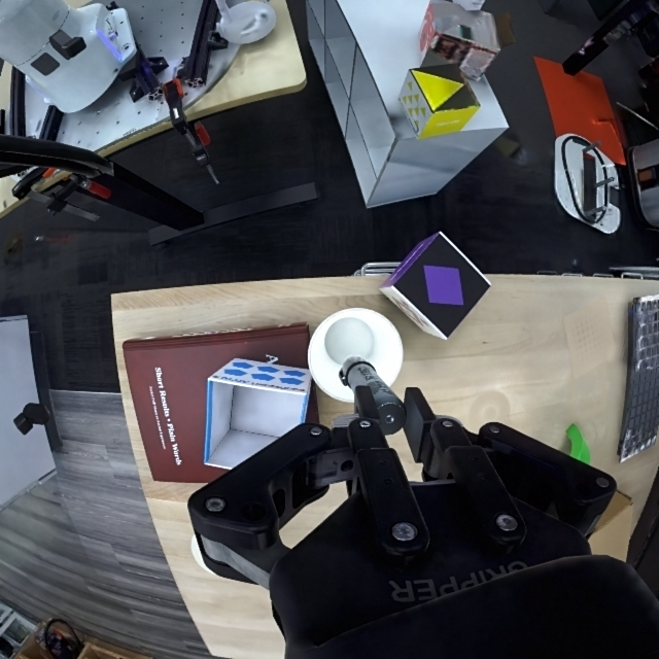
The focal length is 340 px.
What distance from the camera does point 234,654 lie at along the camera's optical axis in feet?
1.608

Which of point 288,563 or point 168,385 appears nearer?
point 288,563

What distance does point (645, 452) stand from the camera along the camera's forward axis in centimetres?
44.8

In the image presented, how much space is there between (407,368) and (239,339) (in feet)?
0.692

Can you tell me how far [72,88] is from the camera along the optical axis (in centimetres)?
29.7

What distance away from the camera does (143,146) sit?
1.208m

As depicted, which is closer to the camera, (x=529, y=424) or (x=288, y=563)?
(x=288, y=563)

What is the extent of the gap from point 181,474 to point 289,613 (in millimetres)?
420

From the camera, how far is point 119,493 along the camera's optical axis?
1.374 m

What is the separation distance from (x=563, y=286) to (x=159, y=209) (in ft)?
3.332

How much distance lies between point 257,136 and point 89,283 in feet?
3.264

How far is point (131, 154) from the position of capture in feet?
3.971

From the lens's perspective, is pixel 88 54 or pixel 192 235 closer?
pixel 88 54

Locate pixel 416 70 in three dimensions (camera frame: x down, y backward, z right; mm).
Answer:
(-505, -511, 170)

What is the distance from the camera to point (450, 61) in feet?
1.859

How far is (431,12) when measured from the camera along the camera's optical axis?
0.480 m

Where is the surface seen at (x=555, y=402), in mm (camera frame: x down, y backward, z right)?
(111, -431, 347)
